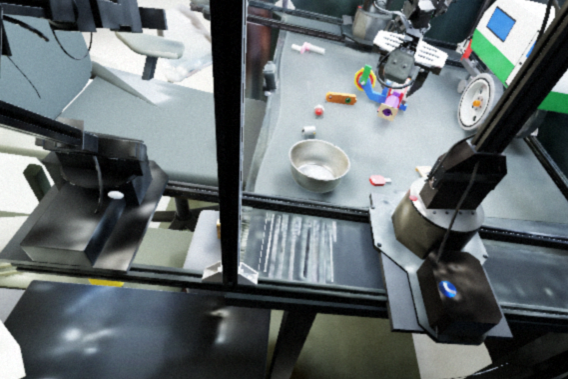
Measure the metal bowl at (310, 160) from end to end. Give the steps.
Physical size ≈ 11.2 cm
Edges: (289, 152), (342, 178)
Size in the image = √((342 - 289)² + (178 - 152)²) = 59 px
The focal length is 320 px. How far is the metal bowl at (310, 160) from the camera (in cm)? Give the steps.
Distance = focal length × physical size / size in the image = 320 × 11.2 / 59 = 60.7 cm
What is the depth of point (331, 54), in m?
1.06
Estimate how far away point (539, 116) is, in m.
0.82
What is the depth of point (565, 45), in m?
0.32
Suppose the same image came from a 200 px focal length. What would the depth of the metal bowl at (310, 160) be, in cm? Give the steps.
Distance = focal length × physical size / size in the image = 200 × 11.2 / 59 = 38.0 cm
